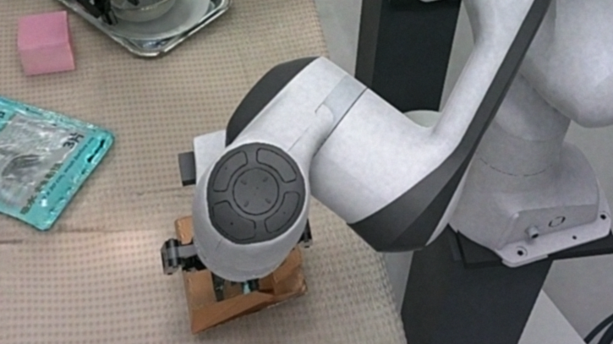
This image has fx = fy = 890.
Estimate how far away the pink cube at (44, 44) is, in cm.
135.0
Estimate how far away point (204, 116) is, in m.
1.288
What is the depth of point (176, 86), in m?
1.325
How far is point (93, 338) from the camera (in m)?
1.044
